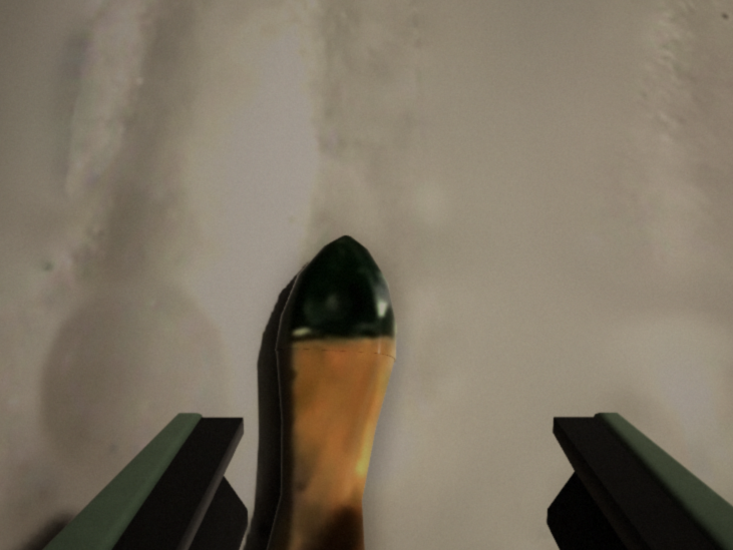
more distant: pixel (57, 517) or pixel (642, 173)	pixel (642, 173)
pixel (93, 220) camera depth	7.7 in
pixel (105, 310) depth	7.3 in
